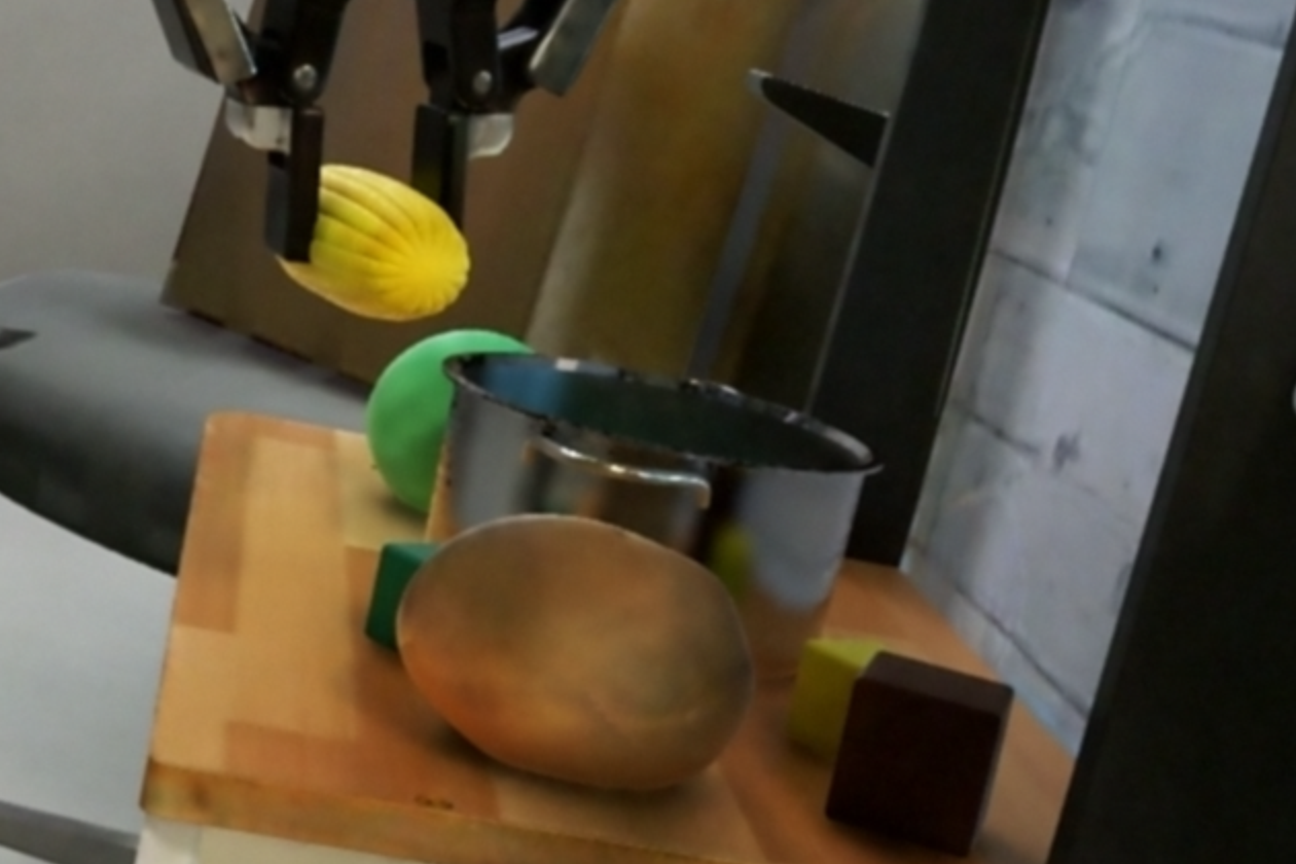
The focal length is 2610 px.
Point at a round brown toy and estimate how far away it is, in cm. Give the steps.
Pixel: (605, 646)
Edges: (401, 599), (752, 700)
Span in the image = √((752 - 401)² + (700 - 599)²) = 365 px
Physical span ≈ 8.3 cm
Distance from the camera = focal length × physical span / span in the image = 2610 × 8.3 / 365 = 59.4 cm
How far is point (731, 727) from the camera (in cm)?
59.6
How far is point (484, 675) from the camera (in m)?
0.574
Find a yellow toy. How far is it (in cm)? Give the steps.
Pixel: (406, 235)
Edges: (349, 310), (411, 189)
Span in the image = √((411 - 349)² + (310 - 189)²) = 136 px
Physical span ≈ 3.3 cm
Distance from the camera = focal length × physical span / span in the image = 2610 × 3.3 / 136 = 63.3 cm
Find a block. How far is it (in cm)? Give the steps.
Pixel: (932, 790)
Edges: (842, 732), (995, 774)
Span in the image = √((995 - 842)² + (774 - 732)²) = 159 px
Physical span ≈ 3.6 cm
Distance from the camera = focal length × physical span / span in the image = 2610 × 3.6 / 159 = 59.1 cm
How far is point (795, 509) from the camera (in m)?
0.705
